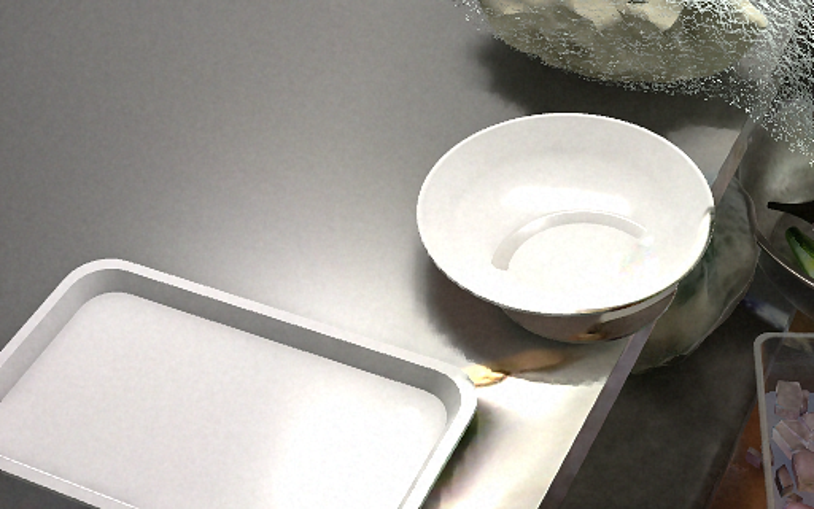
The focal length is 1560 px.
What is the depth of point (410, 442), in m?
0.940
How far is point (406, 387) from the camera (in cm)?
97.2
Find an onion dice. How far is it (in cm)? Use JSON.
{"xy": [790, 400], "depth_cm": 145.5}
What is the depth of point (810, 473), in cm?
139.7
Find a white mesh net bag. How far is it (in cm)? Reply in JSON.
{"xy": [689, 43], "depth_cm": 112.2}
